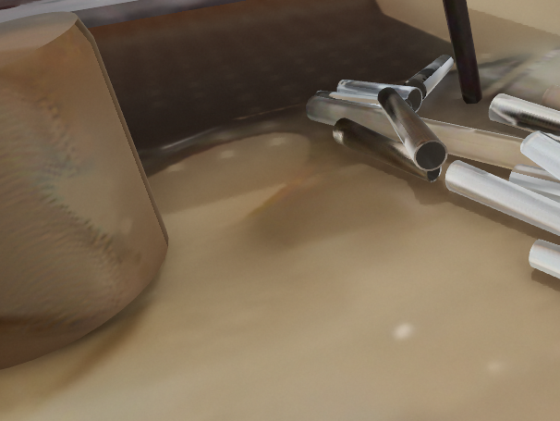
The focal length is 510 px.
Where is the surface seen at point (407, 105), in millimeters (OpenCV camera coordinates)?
(33, -27, 129)

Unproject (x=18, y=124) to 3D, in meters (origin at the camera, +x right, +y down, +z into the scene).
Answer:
(-0.040, -0.013, 0.084)

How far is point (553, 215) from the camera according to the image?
3.70 inches

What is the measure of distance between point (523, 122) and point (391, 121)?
0.124ft

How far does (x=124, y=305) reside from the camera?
104mm

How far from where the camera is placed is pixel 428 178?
124mm

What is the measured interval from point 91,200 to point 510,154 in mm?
92

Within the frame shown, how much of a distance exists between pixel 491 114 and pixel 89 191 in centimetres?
10.8

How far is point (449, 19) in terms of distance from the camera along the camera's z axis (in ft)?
0.458

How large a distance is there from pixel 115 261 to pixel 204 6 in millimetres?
65

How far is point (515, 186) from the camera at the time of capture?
102 millimetres

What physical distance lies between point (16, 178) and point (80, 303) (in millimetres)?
25

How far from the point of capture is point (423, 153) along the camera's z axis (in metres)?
0.121

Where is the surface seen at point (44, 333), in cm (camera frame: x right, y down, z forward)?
(-4.1, 2.2, 9.6)

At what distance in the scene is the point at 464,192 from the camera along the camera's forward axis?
0.111 meters

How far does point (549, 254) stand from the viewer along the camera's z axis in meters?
0.085

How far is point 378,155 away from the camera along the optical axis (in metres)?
0.132
